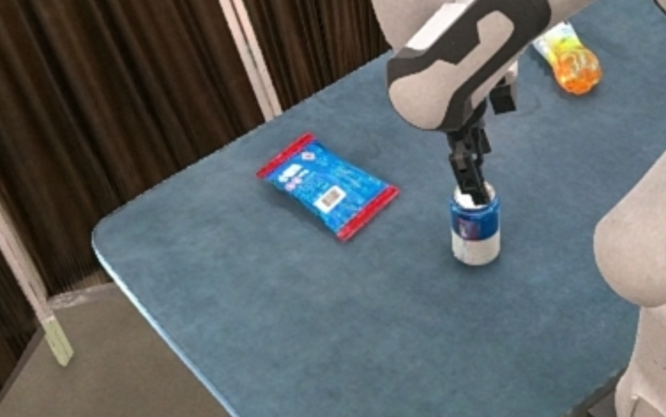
Am I right that pixel (x=453, y=124) is closer to the camera than the drink bottle at (x=569, y=71), or not? Return a boolean.
True

pixel (x=380, y=181) further from lens than pixel (x=544, y=414)
Return a boolean.
True

What is the distance between the camera and pixel (x=426, y=329)? Answer in m.
1.37

